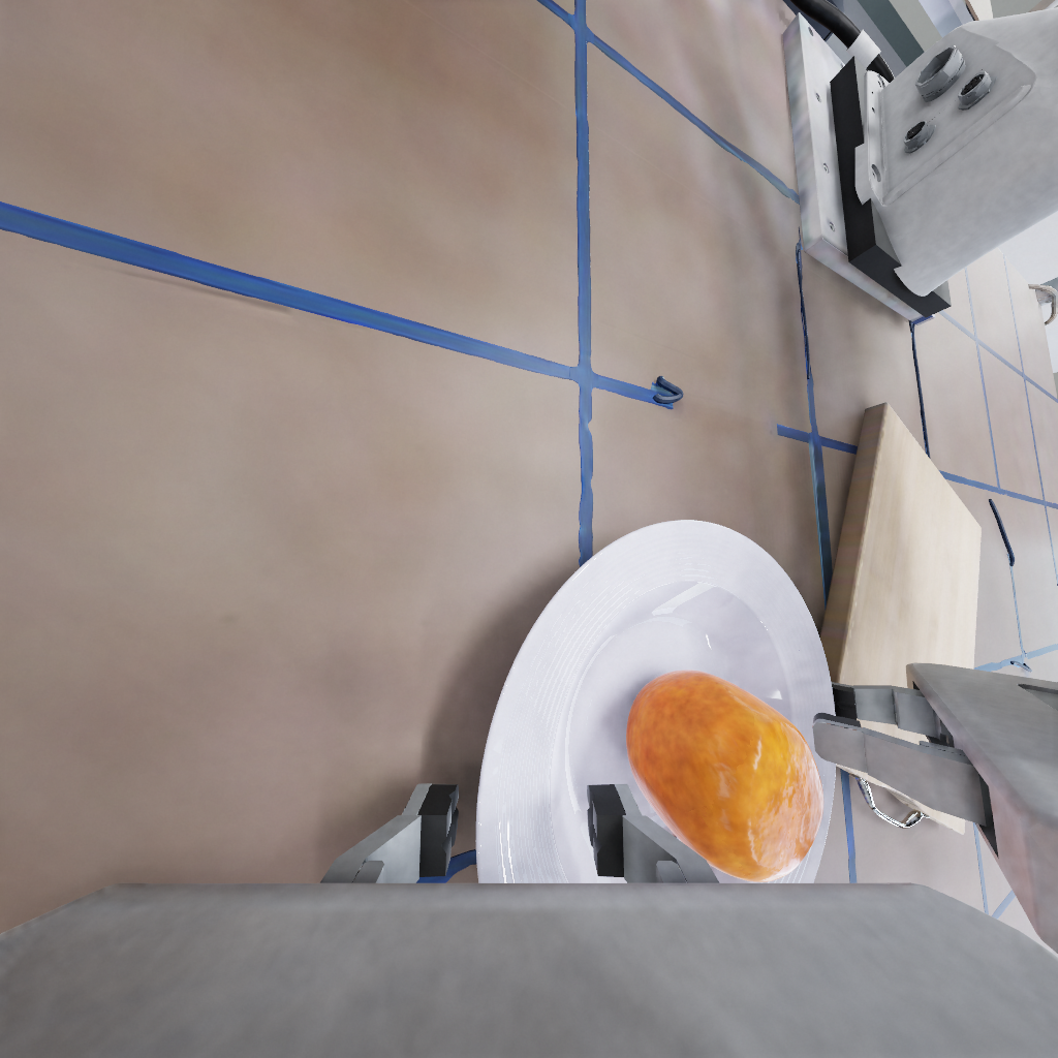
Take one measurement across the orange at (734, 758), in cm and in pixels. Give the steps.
Real span ≈ 6.3 cm
Opposite edges: (674, 833), (774, 709)
Span in the image = √((774 − 674)² + (833 − 709)²) = 159 px
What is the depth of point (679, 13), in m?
0.264
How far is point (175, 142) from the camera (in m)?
0.123
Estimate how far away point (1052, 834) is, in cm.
8.6
